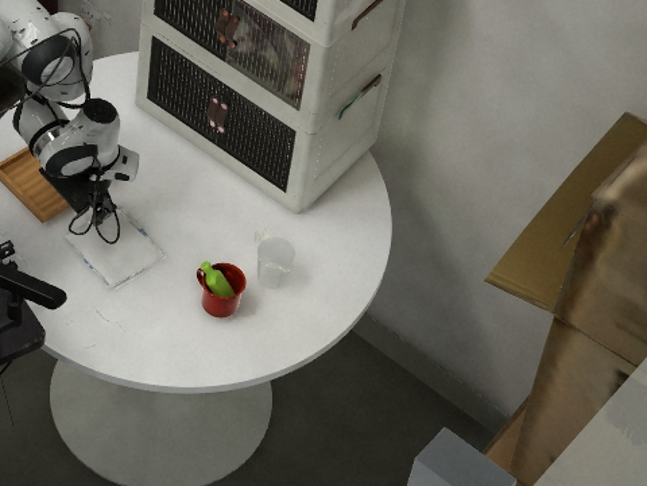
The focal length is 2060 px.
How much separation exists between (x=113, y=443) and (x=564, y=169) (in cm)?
132.4

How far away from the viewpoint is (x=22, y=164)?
4.445 meters

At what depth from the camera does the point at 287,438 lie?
4.995 metres

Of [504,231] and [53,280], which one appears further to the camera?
[504,231]

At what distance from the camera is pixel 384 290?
16.457 ft

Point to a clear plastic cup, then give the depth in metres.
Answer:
[275, 272], 4.274 metres

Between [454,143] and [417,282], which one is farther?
[417,282]

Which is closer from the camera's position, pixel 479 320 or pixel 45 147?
pixel 45 147

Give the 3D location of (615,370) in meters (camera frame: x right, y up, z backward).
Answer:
(0.522, -0.228, -3.683)

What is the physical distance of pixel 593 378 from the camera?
3735mm

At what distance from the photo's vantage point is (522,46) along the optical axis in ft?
13.663

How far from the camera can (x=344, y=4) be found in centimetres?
398.1

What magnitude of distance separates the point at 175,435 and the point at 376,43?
3.881 feet

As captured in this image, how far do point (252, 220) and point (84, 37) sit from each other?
756 millimetres

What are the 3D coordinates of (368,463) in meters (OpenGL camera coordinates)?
(0.109, -0.532, -4.978)

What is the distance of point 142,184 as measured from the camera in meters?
4.461

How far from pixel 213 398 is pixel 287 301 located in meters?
0.744

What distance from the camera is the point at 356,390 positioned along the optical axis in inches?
200.82
